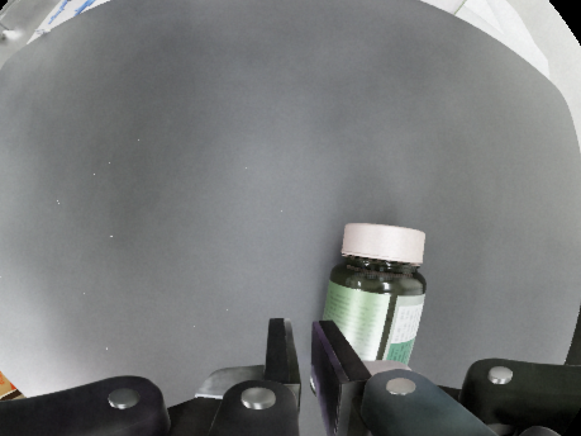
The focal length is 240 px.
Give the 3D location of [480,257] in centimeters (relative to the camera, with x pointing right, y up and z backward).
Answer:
(18.3, -3.6, -18.2)

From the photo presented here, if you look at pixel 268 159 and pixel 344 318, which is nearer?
pixel 344 318

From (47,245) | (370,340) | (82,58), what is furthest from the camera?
(82,58)

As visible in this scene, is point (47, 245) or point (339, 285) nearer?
point (339, 285)

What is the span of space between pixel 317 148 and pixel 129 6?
1.160ft

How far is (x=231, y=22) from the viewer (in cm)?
19.5

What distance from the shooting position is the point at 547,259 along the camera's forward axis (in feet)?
0.606

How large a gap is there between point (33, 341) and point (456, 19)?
2.416ft

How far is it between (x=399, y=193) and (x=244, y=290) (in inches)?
5.67

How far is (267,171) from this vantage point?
18.2 centimetres

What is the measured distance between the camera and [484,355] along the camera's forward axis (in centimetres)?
17.3

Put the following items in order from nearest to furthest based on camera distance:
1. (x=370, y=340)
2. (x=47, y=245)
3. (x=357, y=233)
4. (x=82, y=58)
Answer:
(x=370, y=340)
(x=357, y=233)
(x=47, y=245)
(x=82, y=58)

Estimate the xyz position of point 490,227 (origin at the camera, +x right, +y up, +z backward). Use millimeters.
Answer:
(199, -7, -184)

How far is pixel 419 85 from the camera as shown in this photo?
0.194 m

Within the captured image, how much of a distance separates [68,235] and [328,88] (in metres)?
0.288

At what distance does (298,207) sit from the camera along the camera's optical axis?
0.592ft

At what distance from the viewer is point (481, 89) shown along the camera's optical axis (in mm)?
199

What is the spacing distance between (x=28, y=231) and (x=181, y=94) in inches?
9.99

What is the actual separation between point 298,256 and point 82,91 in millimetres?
309

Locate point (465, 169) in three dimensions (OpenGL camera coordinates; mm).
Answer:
(167, 48, -188)

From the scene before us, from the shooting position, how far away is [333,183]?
18.3cm

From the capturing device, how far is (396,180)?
0.605ft
